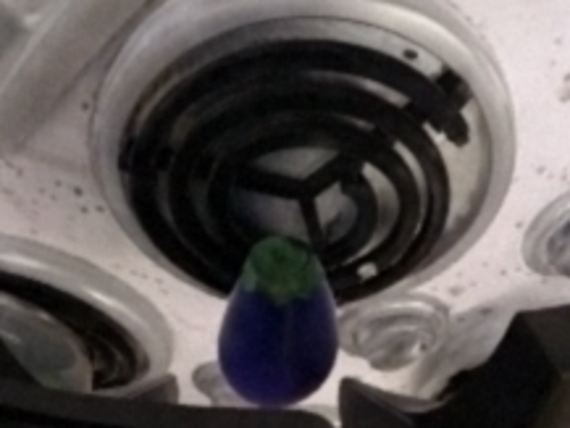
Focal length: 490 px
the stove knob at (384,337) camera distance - 8.2 inches
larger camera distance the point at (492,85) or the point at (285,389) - the point at (285,389)
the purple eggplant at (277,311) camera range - 5.0 inches
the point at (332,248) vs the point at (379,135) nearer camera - the point at (379,135)
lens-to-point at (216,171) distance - 5.2 inches
